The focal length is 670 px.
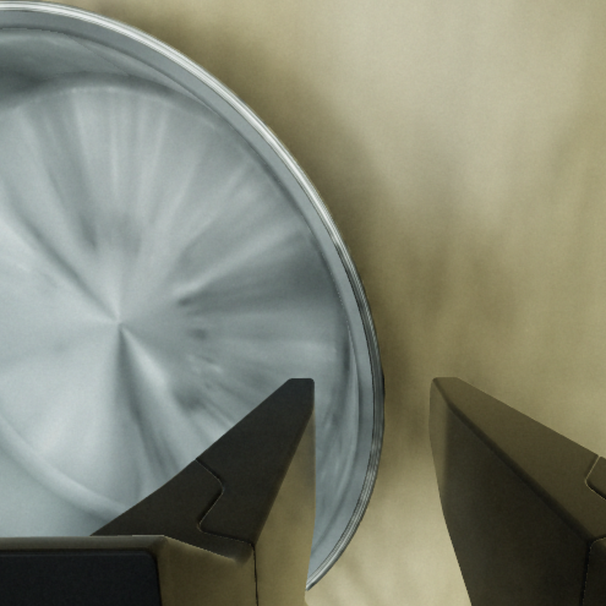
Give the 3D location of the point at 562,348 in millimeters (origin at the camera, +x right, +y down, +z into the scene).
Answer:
(43, 8, 112)

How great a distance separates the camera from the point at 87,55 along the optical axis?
0.112 m

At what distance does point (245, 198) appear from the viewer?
0.122m

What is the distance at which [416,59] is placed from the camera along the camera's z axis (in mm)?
104

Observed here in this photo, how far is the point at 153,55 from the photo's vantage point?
0.097 meters

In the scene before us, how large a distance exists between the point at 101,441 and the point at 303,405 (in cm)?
8.0

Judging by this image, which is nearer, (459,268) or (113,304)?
(459,268)

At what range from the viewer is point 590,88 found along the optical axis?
0.320ft

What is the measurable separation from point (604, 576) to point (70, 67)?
0.114m

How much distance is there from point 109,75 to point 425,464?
93 mm

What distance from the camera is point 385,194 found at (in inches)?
4.47

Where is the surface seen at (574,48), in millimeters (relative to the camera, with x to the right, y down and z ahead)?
(40, -37, 97)

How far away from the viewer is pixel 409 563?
0.454ft

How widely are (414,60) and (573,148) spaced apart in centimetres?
2.8

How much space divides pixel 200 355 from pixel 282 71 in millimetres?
58

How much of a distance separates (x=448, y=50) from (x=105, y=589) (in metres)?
0.092

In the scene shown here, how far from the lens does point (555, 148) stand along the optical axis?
102 mm

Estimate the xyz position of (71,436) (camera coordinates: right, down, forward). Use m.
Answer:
(-0.054, 0.031, 0.158)

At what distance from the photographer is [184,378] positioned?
0.140 meters
